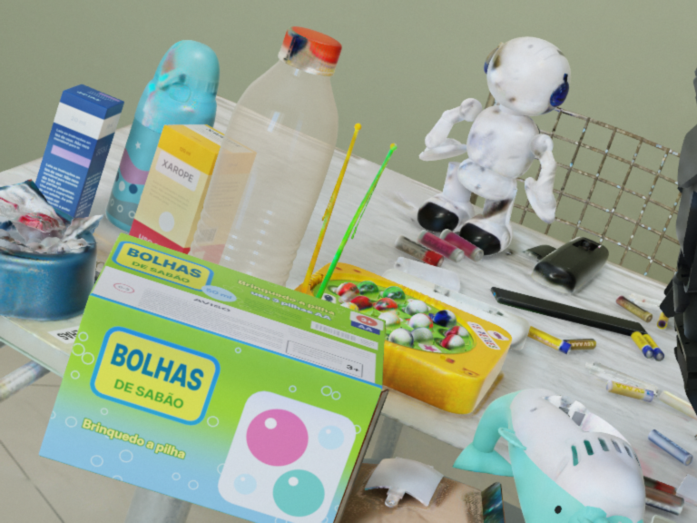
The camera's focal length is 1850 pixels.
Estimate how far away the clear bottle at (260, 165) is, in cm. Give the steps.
Actual span ~ 8.2 cm
Opposite edges: (218, 151), (322, 186)
Apparent span = sqrt((322 - 218)**2 + (186 - 151)**2) = 110 px
Distance = focal length * actual span / apparent span = 1850 * 8.2 / 110 = 137.9 cm
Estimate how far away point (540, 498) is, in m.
1.234
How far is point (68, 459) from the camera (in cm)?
113.3
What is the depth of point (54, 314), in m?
1.291
